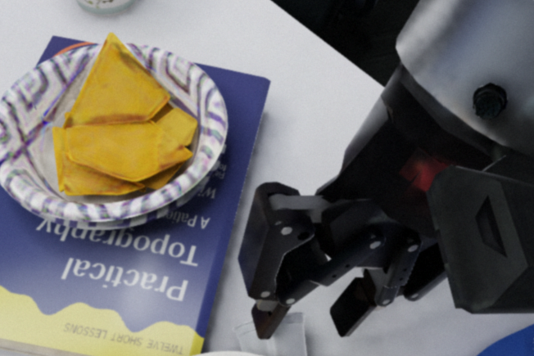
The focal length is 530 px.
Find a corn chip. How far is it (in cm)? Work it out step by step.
Position in the image: (132, 160)
Opposite edges: (69, 157), (185, 146)
Span in the image = sqrt((185 - 69)^2 + (157 - 146)^2) = 117 px
True span ≈ 7.4 cm
Depth = focal length * true span / span in the image = 530 * 7.4 / 117 = 33.5 cm
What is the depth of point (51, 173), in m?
0.359
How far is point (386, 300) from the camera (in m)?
0.313
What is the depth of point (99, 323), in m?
0.324
